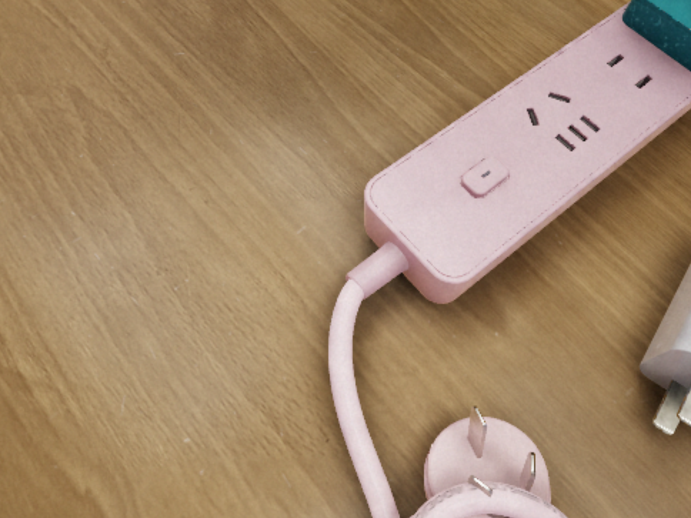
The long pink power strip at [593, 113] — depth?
Its depth is about 18.9 cm.
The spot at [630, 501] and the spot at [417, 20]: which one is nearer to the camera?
It looks like the spot at [630, 501] is nearer.
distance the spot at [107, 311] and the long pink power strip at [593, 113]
approx 17.9 cm
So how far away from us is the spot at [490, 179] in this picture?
17.4 cm or so.
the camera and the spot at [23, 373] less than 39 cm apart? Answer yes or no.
yes
